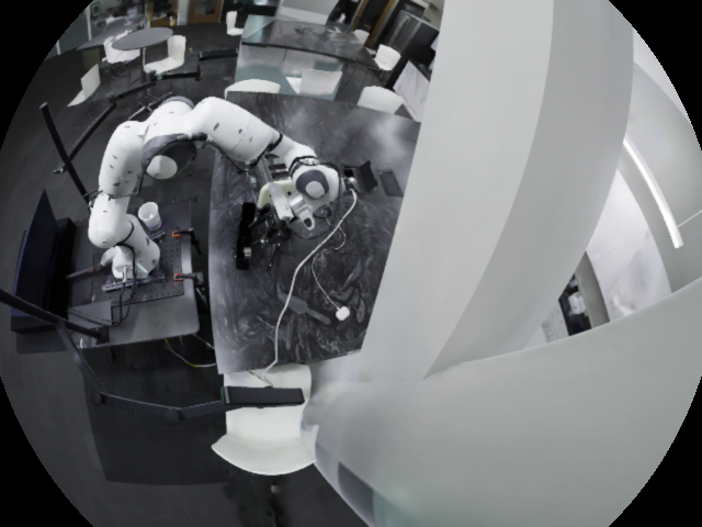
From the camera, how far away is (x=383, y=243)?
50.71 inches

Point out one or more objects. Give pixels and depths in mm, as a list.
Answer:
- flat grey utensil (293, 304): 984 mm
- paper cup (154, 221): 803 mm
- black cutlery holder (246, 213): 1034 mm

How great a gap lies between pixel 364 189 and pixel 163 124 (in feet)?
3.80

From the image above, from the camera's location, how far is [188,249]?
89.3 centimetres

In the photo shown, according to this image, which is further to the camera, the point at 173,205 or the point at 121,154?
the point at 173,205

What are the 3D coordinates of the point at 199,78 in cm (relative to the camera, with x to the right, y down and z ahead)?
(-65.5, -79.7, 75.0)

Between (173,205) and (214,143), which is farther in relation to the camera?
(173,205)

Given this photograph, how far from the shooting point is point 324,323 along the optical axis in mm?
1002

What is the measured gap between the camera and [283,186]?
1022 mm

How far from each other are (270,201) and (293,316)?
1.679ft

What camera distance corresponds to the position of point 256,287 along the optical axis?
95.8 cm

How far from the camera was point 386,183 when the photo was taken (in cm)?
149.6

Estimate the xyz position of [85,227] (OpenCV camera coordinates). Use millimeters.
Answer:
(-1235, -165, 703)

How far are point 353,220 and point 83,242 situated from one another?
136.1 centimetres

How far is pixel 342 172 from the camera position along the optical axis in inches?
55.01

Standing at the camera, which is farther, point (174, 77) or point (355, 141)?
point (355, 141)

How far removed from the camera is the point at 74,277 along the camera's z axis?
59.6 centimetres

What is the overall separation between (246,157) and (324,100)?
1.60 meters
